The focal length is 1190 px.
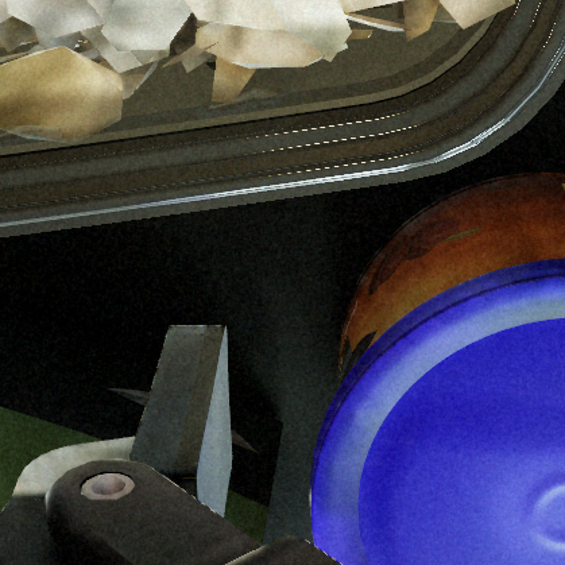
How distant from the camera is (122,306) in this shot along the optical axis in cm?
25.9

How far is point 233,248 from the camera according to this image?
25.2 centimetres

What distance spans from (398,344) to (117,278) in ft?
0.290

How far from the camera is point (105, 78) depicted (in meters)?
0.193

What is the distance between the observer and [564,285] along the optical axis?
0.180 metres

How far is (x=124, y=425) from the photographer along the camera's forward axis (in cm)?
23.8

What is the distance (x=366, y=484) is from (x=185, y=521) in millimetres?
94

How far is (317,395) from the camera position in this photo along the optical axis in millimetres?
263

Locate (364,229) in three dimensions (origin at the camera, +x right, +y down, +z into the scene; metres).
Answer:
(0.017, -0.011, 0.248)

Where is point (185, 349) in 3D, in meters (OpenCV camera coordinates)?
(-0.012, 0.008, 0.147)

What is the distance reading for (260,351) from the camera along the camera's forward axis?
26.0 centimetres

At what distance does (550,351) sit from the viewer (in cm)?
18.6

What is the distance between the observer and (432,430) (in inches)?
7.58

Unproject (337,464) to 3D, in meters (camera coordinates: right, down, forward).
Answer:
(0.009, 0.030, 0.195)

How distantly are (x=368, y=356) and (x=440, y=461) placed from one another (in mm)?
22
